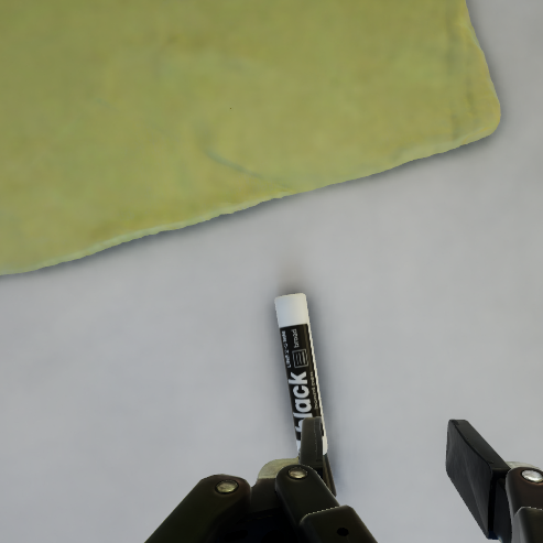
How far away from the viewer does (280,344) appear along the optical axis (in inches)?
9.95

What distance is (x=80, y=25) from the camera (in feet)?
0.95

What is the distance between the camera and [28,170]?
0.28 metres

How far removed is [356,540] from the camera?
76mm

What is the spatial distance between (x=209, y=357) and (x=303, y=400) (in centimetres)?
6.4

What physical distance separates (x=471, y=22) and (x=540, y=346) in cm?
21.6

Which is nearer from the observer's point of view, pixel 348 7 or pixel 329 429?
pixel 329 429

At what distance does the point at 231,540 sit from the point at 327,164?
21.3 cm

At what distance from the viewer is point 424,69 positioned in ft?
0.86

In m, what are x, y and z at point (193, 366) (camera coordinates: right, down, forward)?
(-0.045, 0.057, 0.256)

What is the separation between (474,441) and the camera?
0.13 m

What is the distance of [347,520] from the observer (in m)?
0.08

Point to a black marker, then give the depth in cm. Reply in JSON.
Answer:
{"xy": [296, 373], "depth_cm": 23.1}

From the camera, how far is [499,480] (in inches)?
4.29

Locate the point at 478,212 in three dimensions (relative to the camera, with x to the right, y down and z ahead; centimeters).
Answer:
(13.2, -3.7, 25.1)

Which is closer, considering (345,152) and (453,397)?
(453,397)

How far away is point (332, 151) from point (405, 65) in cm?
7.4
